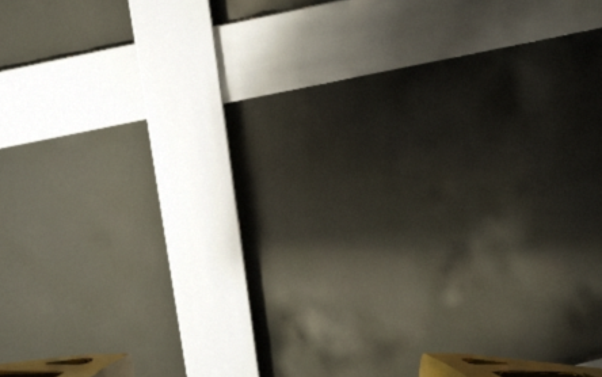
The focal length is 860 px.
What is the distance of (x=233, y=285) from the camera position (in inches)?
6.47

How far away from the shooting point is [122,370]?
12.2 cm

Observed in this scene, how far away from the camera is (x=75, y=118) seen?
0.156 m

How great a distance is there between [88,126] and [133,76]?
0.042 feet

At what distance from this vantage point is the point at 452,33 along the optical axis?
0.502 feet

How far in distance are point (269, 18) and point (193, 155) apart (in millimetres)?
29

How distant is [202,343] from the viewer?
0.168 meters

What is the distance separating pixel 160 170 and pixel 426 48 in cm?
5.3

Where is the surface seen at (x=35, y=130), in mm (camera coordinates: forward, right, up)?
(157, -49, 11)

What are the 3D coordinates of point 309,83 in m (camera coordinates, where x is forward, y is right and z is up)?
(0.155, 0.002, 0.019)

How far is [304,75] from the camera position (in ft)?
0.508

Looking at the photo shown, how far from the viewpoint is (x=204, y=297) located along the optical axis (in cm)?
16.5

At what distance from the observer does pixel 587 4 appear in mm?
152

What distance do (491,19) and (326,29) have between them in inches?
1.16

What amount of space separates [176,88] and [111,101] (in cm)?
1.3

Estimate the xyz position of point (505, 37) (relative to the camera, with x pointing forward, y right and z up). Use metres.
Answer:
(0.153, 0.036, 0.027)

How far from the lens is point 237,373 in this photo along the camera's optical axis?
6.68 inches

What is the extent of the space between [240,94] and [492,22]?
0.047 m
